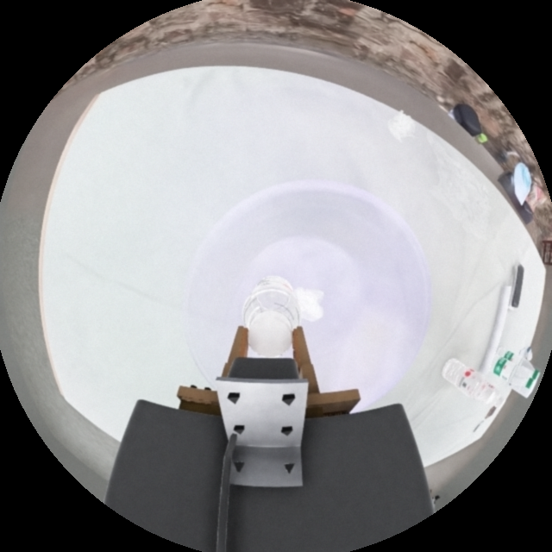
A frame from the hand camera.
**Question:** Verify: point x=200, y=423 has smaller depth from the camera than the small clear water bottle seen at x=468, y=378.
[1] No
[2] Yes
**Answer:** 2

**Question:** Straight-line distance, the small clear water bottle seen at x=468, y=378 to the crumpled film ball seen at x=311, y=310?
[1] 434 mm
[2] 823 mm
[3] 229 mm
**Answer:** 1

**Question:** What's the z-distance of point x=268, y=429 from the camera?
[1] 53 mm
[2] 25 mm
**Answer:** 1

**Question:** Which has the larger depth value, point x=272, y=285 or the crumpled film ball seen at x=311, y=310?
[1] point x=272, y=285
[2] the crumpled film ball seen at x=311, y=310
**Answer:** 2

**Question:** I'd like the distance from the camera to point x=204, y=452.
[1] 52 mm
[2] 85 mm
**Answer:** 1

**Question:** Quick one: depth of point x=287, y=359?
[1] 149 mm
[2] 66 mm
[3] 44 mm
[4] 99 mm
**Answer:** 2

